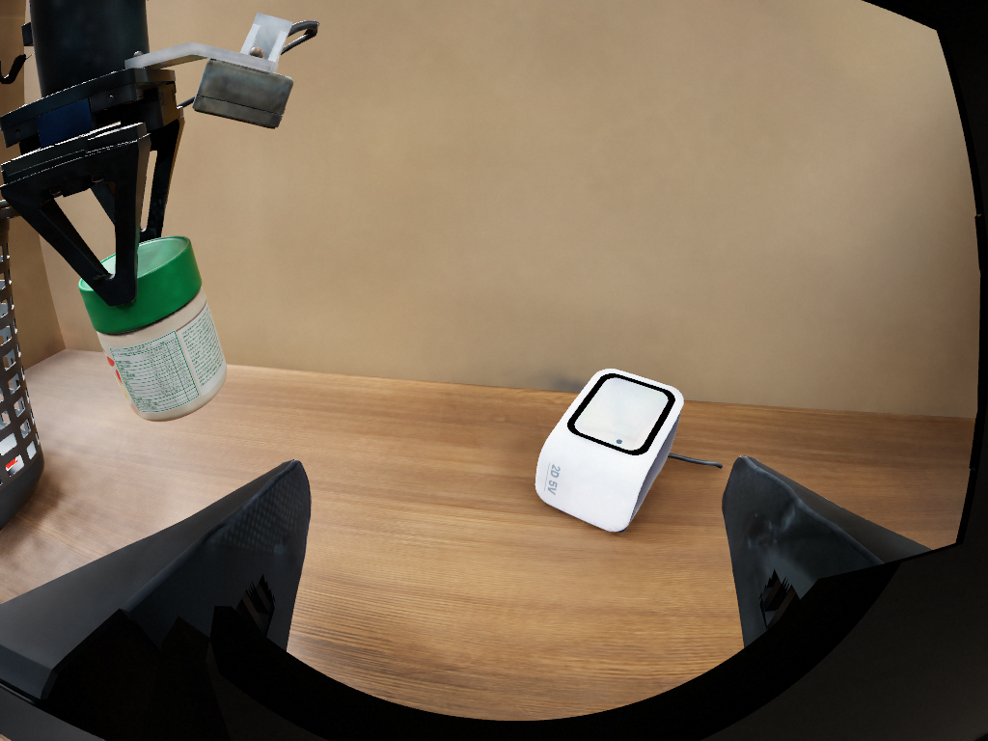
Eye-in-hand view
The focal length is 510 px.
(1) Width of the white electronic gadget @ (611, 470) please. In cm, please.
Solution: around 9.7 cm
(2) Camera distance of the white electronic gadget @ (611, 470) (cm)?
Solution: around 37.5 cm
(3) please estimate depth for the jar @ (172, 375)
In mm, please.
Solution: around 222 mm
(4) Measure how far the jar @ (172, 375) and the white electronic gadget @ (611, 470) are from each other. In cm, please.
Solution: around 30.6 cm
